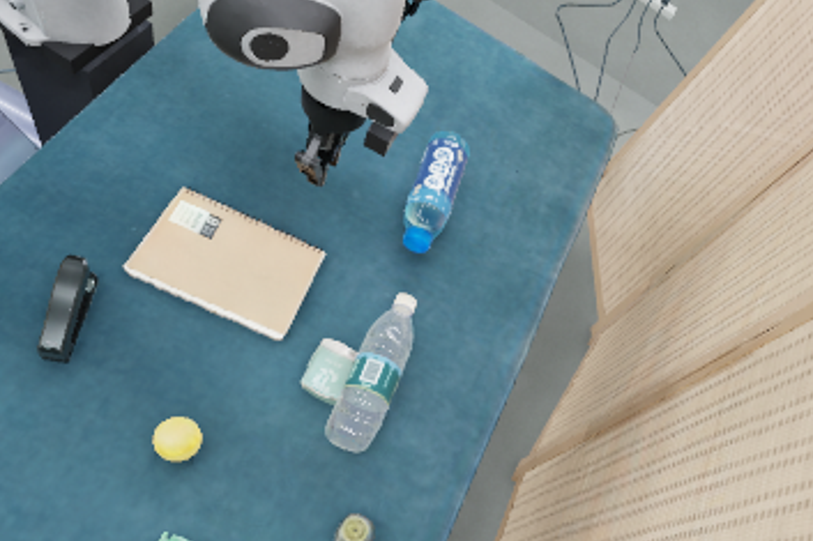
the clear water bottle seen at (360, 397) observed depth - 0.832 m
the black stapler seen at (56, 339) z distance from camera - 0.759 m
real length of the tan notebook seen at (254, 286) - 0.214 m
